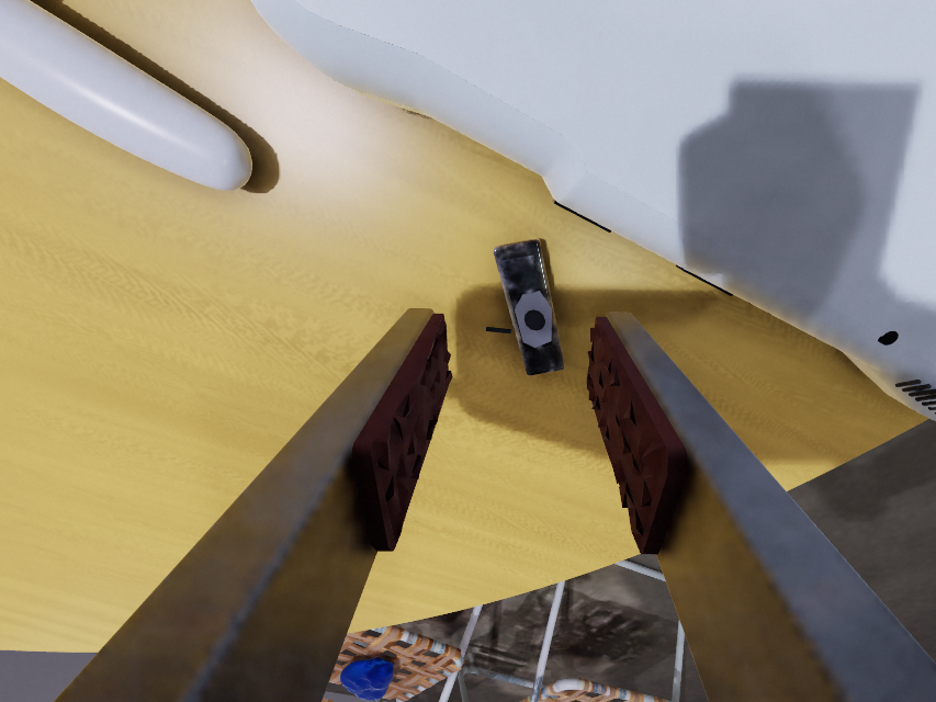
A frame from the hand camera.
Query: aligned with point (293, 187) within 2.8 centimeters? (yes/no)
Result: no
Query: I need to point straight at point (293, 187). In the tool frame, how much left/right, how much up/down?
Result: 5.4 centimeters left, 3.1 centimeters up
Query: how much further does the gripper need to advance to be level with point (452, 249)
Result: approximately 2.6 centimeters
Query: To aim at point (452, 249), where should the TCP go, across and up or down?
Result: 1.7 centimeters left, 1.6 centimeters up
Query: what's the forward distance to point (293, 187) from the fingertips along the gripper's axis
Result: approximately 2.6 centimeters
